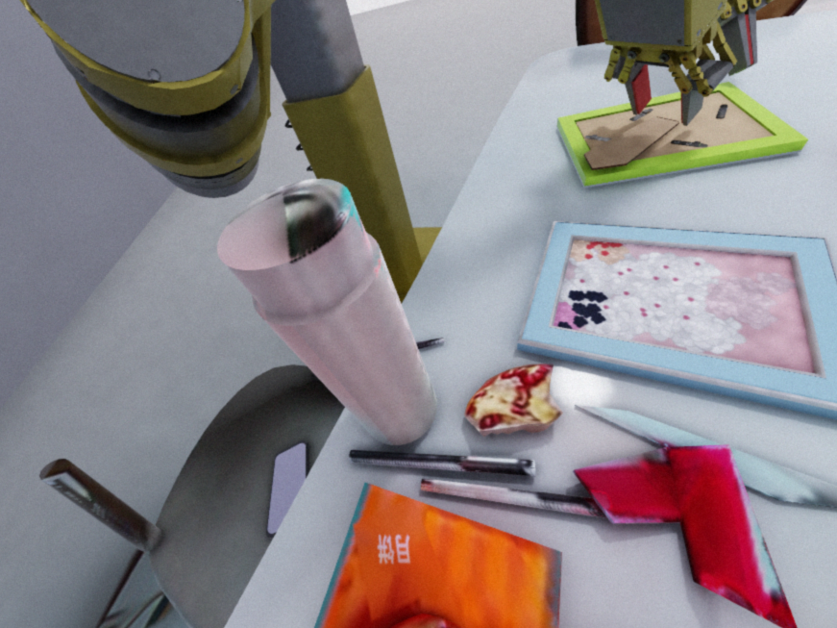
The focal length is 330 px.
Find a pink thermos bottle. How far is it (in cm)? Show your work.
Pixel: (346, 335)
Edges: (292, 350), (391, 280)
Apparent span = √((391 − 292)² + (350 − 280)²) = 121 px
Physical span ≈ 6.1 cm
Distance from the camera = focal length × physical span ÷ apparent span = 330 × 6.1 ÷ 121 = 16.6 cm
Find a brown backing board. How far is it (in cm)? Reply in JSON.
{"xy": [654, 123], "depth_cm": 43.2}
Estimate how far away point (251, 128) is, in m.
0.185
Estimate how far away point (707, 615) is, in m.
0.181
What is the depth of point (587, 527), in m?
0.216
